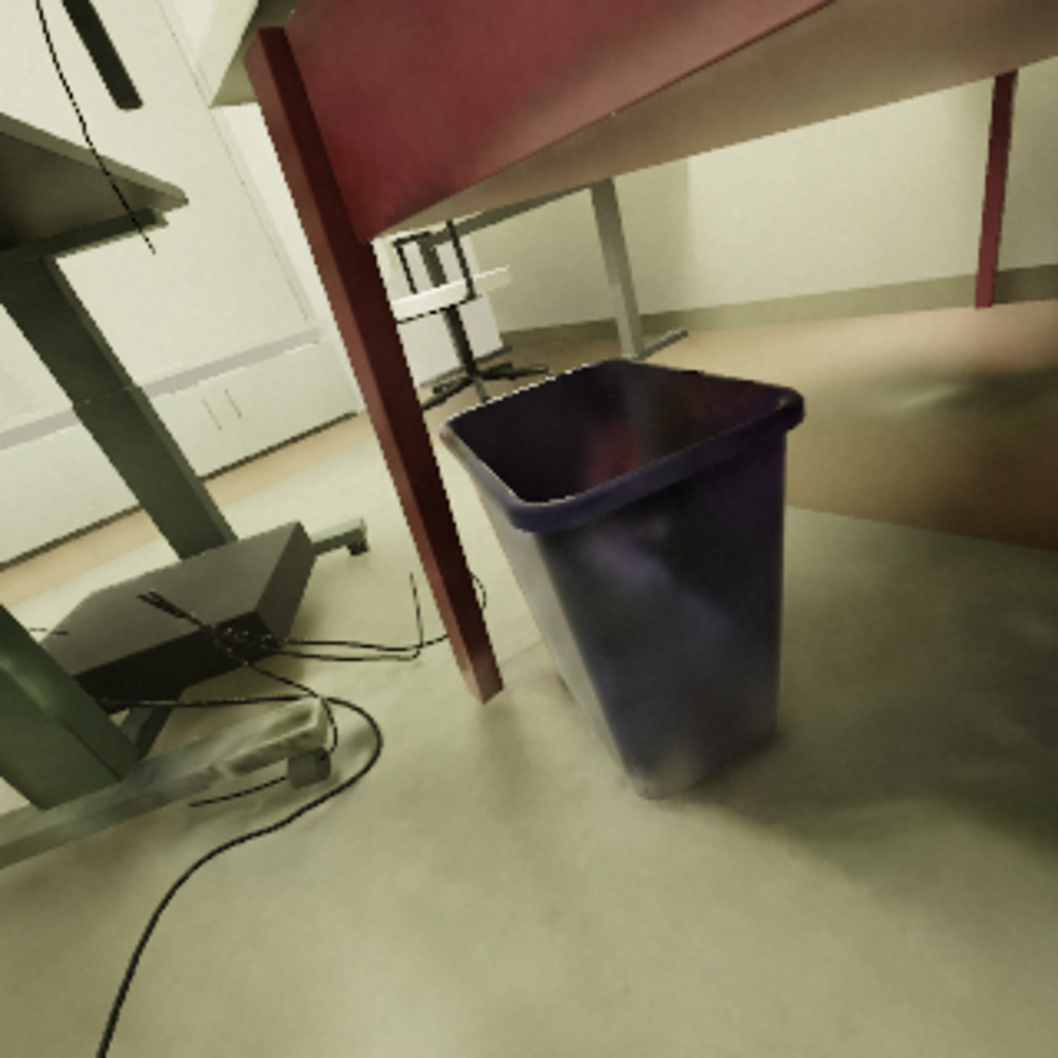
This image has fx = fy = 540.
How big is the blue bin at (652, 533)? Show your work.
Real size ~ 47.8 cm
Opposite edges: (593, 363), (779, 730)
Size in pixels = sqrt((779 - 593)**2 + (730 - 363)**2) = 411 px
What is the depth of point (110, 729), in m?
0.703
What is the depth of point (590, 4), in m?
0.223
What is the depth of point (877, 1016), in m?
0.384
